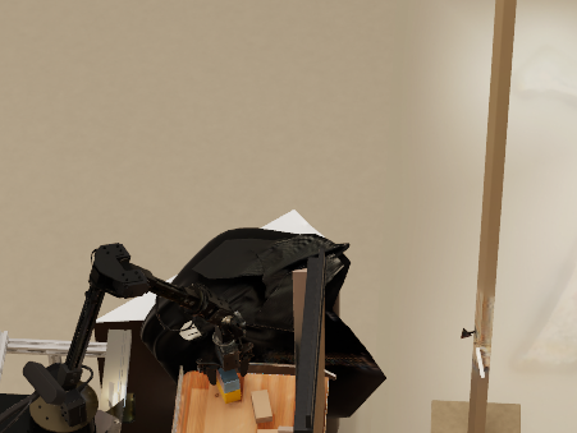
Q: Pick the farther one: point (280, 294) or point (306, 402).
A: point (280, 294)
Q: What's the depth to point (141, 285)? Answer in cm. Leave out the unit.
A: 386
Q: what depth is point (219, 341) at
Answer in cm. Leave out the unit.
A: 414
